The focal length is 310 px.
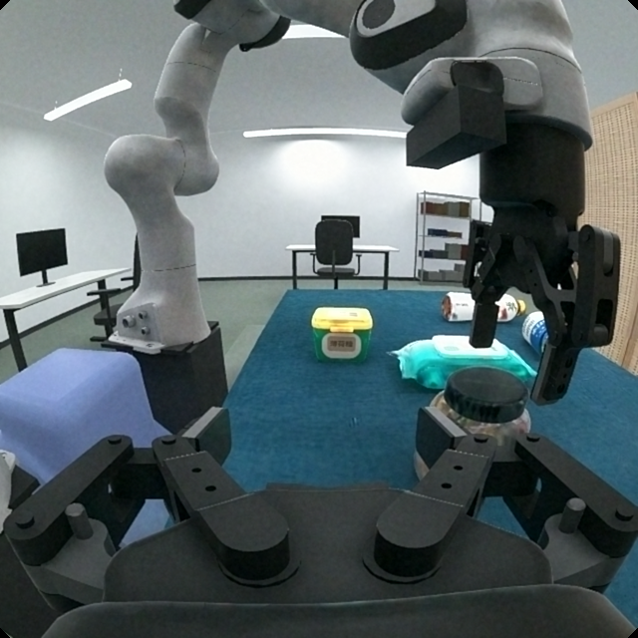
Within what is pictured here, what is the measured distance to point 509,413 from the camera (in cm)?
17.2

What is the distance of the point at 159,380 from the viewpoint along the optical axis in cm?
52.8

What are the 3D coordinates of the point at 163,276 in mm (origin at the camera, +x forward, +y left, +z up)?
(485, 271, 74)

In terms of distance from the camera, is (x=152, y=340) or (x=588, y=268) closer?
(x=588, y=268)

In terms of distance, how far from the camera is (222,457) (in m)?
0.115

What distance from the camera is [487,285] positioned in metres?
0.207

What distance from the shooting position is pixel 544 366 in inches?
5.41

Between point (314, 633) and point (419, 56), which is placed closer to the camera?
point (314, 633)

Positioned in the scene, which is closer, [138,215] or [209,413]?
[209,413]

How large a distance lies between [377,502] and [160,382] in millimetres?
573

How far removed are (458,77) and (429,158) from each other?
5.8 cm

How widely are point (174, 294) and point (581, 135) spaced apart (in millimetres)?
571

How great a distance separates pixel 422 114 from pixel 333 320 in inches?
12.74

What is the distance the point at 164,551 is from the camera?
3.9 centimetres

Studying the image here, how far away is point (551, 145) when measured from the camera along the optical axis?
0.113 meters

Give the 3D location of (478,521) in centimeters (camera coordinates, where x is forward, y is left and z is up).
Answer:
(4.8, -3.3, -4.2)

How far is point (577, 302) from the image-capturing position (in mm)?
112

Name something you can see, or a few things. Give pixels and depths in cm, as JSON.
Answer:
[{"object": "green box", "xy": [346, 326], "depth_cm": 44.1}]
